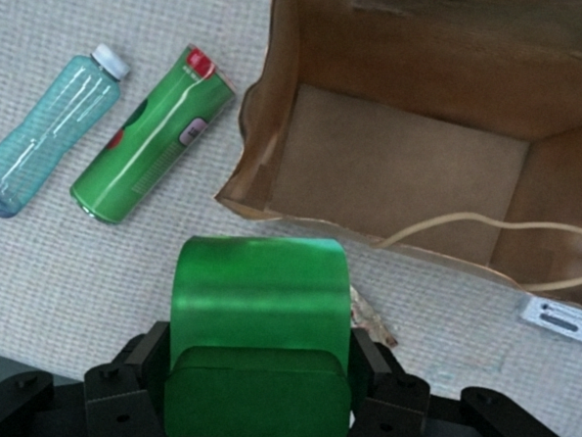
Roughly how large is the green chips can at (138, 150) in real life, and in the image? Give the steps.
Physical size ≈ 20.7 cm
Endpoints: (84, 211), (215, 65)
Size in the image = √((215 − 84)² + (211 − 65)²) = 196 px
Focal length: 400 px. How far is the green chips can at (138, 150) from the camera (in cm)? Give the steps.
Distance = focal length × physical size ÷ size in the image = 400 × 20.7 ÷ 196 = 42.2 cm
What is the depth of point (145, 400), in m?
0.08
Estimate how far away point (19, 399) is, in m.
0.09
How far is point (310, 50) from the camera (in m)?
0.37
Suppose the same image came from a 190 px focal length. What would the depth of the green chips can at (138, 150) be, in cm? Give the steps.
Distance = focal length × physical size ÷ size in the image = 190 × 20.7 ÷ 196 = 20.1 cm
